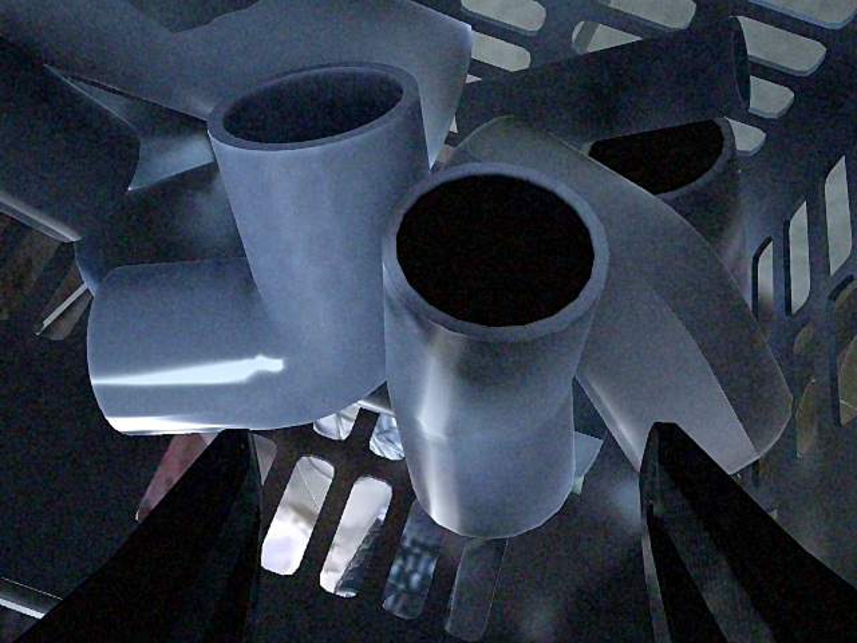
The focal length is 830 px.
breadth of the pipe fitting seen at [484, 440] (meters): 0.040
